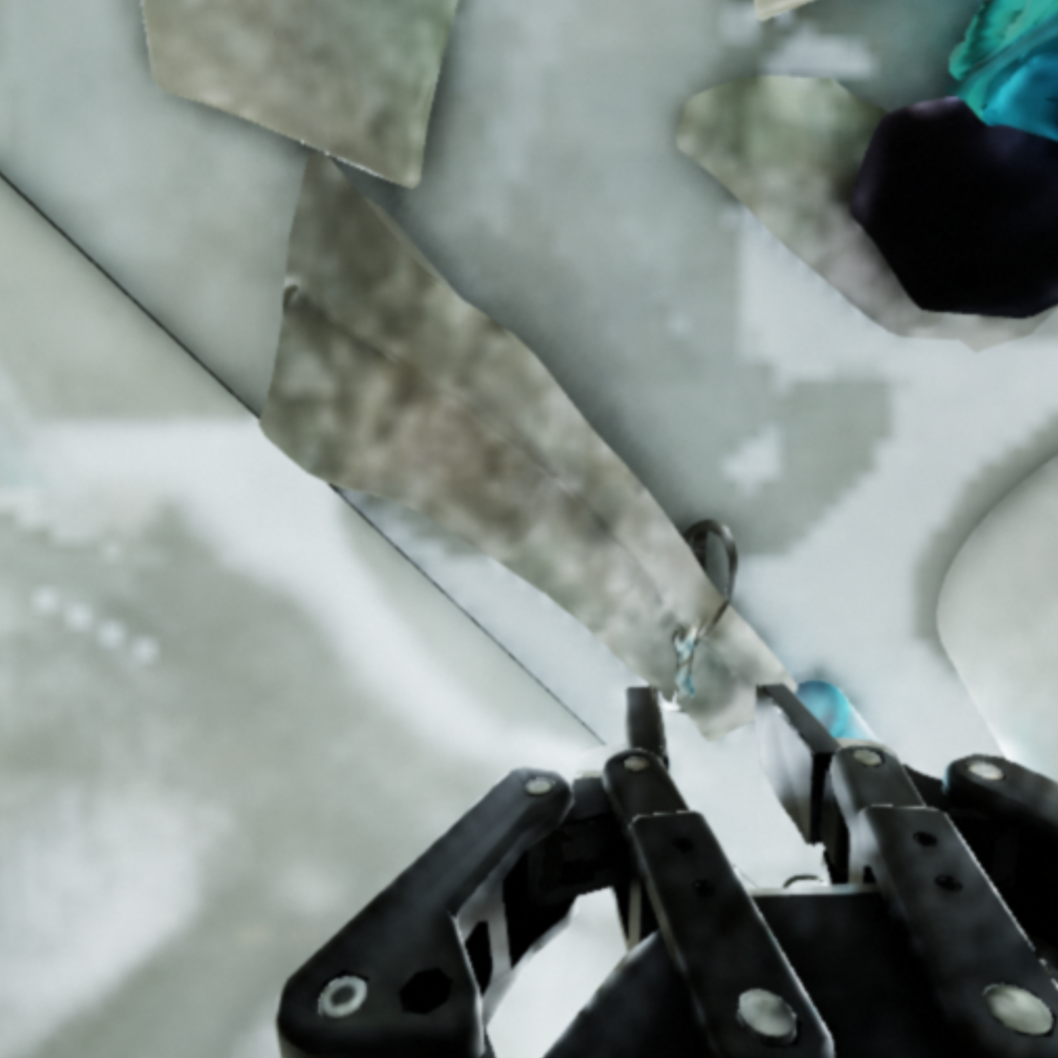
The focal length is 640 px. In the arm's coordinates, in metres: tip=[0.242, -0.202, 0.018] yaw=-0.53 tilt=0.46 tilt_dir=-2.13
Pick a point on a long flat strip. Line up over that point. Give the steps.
Long flat strip: pixel (556, 503)
Going straight down, the gripper lands at: (686, 625)
Error right in the picture ≈ -0.035 m
Error up in the picture ≈ 0.047 m
Picture right, in the arm's axes = (cos(yaw), sin(yaw)) = (cos(-0.53), sin(-0.53)) = (0.863, -0.506)
Picture up, in the arm's axes = (-sin(yaw), cos(yaw)) = (0.506, 0.863)
Move = error right * picture right + error up * picture up = -0.035 * (0.863, -0.506) + 0.047 * (0.506, 0.863) = (-0.006, 0.058) m
Target = tip + move = (0.242, -0.202) + (-0.006, 0.058) = (0.236, -0.144) m
Length of the move = sqrt((-0.006)^2 + 0.058^2) = 0.058 m
Lined up to begin with (within 0.02 m)? 0.058 >= 0.02, so no
